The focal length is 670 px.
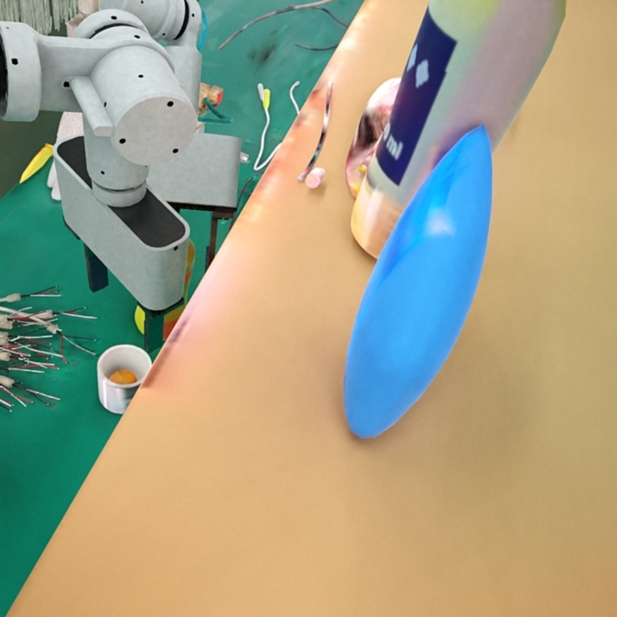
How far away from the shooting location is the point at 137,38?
0.449 metres

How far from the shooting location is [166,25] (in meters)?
0.785

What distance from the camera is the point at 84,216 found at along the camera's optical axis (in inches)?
24.62

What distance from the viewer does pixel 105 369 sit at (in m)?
0.833

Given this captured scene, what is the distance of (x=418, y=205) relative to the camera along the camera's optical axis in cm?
32.9

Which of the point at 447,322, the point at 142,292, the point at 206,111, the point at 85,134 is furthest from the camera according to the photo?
the point at 206,111

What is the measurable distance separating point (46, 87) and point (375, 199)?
230 mm

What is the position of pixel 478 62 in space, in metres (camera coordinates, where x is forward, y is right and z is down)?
(0.330, 0.084, -0.121)

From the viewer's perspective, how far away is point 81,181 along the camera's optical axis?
59.3cm

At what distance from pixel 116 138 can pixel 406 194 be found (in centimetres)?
19.1

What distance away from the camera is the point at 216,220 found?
0.855 meters

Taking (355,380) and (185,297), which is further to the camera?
(185,297)

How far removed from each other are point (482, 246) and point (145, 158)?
9.81 inches

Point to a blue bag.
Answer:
(417,322)

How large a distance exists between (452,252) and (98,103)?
26.4 cm

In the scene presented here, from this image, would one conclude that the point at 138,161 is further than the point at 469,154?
Yes

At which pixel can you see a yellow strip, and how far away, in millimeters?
(43, 158), 1066 millimeters

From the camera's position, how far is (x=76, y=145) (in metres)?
0.619

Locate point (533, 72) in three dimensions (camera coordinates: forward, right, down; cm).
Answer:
(34.1, 11.5, -12.0)
